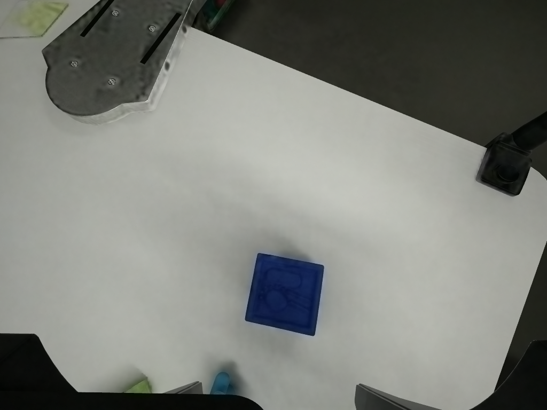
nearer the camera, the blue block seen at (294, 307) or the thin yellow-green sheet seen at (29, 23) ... The blue block.
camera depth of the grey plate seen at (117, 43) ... 41 centimeters.
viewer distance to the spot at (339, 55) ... 128 centimeters.
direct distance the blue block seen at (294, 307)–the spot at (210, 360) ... 15 centimeters.
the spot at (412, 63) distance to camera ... 124 centimeters.
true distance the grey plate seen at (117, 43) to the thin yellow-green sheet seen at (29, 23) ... 18 centimeters.
